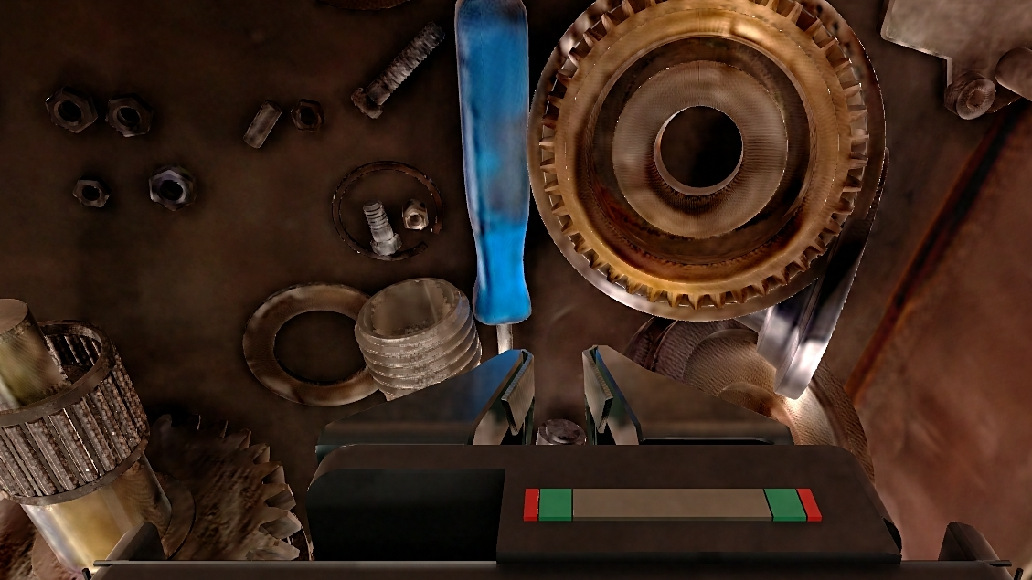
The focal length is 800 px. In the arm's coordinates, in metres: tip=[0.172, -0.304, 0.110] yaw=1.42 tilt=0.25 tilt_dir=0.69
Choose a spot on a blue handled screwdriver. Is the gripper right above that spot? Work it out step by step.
Blue handled screwdriver: pixel (497, 187)
Where the gripper would land: (521, 237)
Offset right in the picture ~ -0.007 m
Offset up in the picture ~ 0.017 m
Picture right, in the arm's axes = (cos(yaw), sin(yaw)) = (cos(1.42), sin(1.42)) = (0.150, 0.989)
Picture up, in the arm's axes = (-sin(yaw), cos(yaw)) = (-0.989, 0.150)
Move = offset right * picture right + offset up * picture up = -0.007 * (0.150, 0.989) + 0.017 * (-0.989, 0.150) = (-0.018, -0.004) m
New position = tip + move = (0.172, -0.304) + (-0.018, -0.004) = (0.154, -0.308) m
Distance to move = sqrt((-0.018)**2 + (-0.004)**2) = 0.018 m
Lined up (within 0.02 m)? 0.018 < 0.02, so yes
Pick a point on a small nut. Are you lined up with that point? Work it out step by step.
Small nut: pixel (162, 196)
Where the gripper would land: (521, 237)
Offset right in the picture ~ -0.098 m
Offset up in the picture ~ 0.017 m
Picture right, in the arm's axes = (cos(yaw), sin(yaw)) = (cos(1.42), sin(1.42)) = (0.150, 0.989)
Picture up, in the arm's axes = (-sin(yaw), cos(yaw)) = (-0.989, 0.150)
Move = offset right * picture right + offset up * picture up = -0.098 * (0.150, 0.989) + 0.017 * (-0.989, 0.150) = (-0.032, -0.094) m
New position = tip + move = (0.172, -0.304) + (-0.032, -0.094) = (0.140, -0.398) m
Distance to move = sqrt((-0.032)**2 + (-0.094)**2) = 0.099 m
Lined up (within 0.02 m)? 0.099 >= 0.02, so no
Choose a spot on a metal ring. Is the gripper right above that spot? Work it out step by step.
Metal ring: pixel (261, 352)
Where the gripper would land: (521, 237)
Offset right in the picture ~ -0.085 m
Offset up in the picture ~ -0.041 m
Picture right, in the arm's axes = (cos(yaw), sin(yaw)) = (cos(1.42), sin(1.42)) = (0.150, 0.989)
Picture up, in the arm's axes = (-sin(yaw), cos(yaw)) = (-0.989, 0.150)
Move = offset right * picture right + offset up * picture up = -0.085 * (0.150, 0.989) + (-0.041) * (-0.989, 0.150) = (0.028, -0.090) m
New position = tip + move = (0.172, -0.304) + (0.028, -0.090) = (0.200, -0.394) m
Distance to move = sqrt(0.028**2 + (-0.090)**2) = 0.094 m
Lined up (within 0.02 m)? 0.094 >= 0.02, so no
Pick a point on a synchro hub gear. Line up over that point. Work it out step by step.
Synchro hub gear: pixel (793, 195)
Where the gripper would land: (521, 237)
Offset right in the picture ~ 0.070 m
Offset up in the picture ~ 0.021 m
Picture right, in the arm's axes = (cos(yaw), sin(yaw)) = (cos(1.42), sin(1.42)) = (0.150, 0.989)
Picture up, in the arm's axes = (-sin(yaw), cos(yaw)) = (-0.989, 0.150)
Move = offset right * picture right + offset up * picture up = 0.070 * (0.150, 0.989) + 0.021 * (-0.989, 0.150) = (-0.010, 0.072) m
New position = tip + move = (0.172, -0.304) + (-0.010, 0.072) = (0.162, -0.232) m
Distance to move = sqrt((-0.010)**2 + 0.072**2) = 0.073 m
Lined up already (within 0.02 m)? 0.073 >= 0.02, so no
